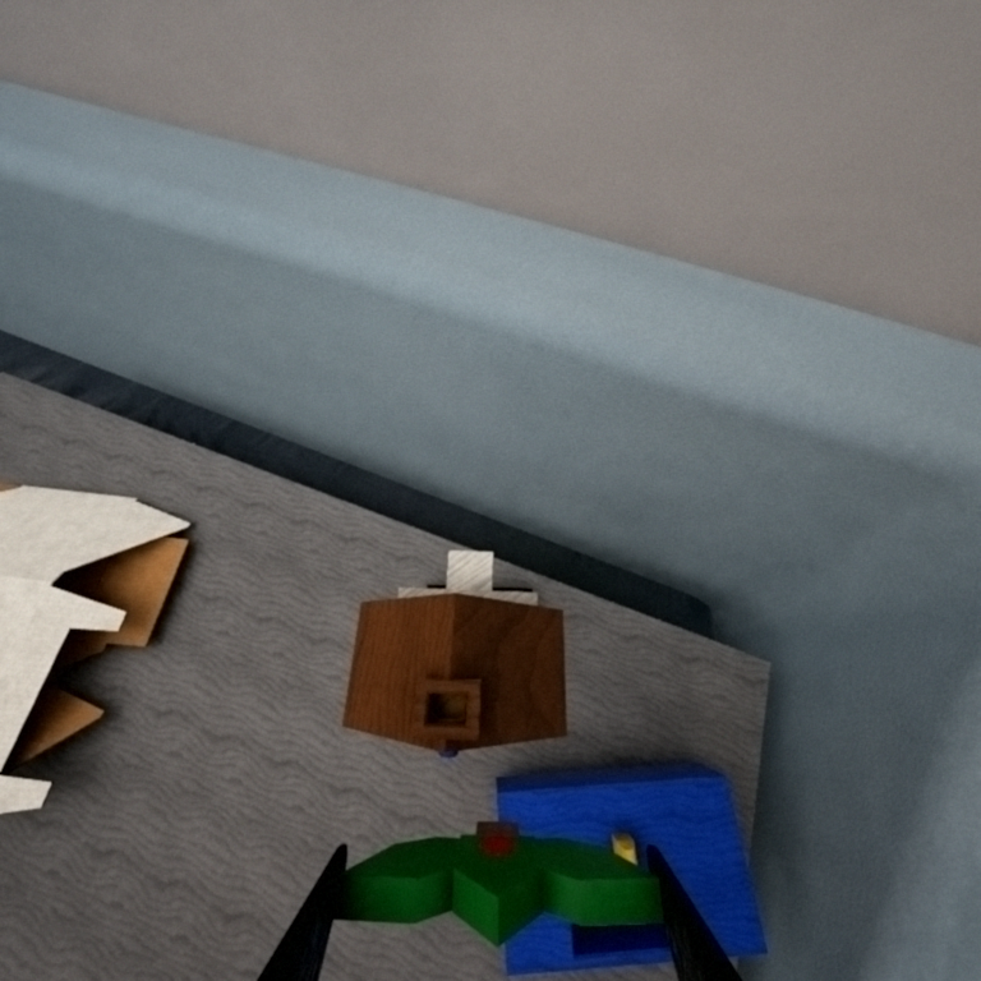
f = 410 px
Q1. For the TCP to reach the clock at x=436, y=667, what translation is needed in the TCP frame?
A1. Expressed in the hand's own frame, the displacement to the clock at x=436, y=667 is 2.1 cm to the left, 0.4 cm up and 5.3 cm forward.

